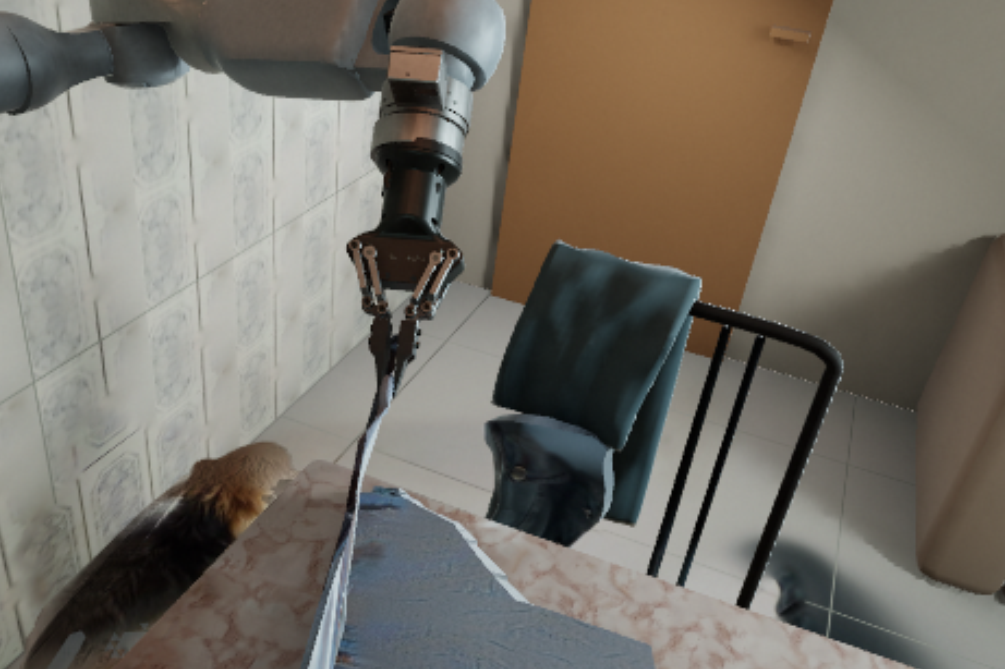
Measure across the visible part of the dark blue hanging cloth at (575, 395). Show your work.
Physical size: about 26.6 cm
Opposite edges: (497, 374), (666, 420)
Size in the image = sqrt((666 - 497)^2 + (420 - 374)^2) = 175 px
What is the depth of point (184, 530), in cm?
181.1
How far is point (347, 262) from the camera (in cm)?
266.7
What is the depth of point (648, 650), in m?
0.976
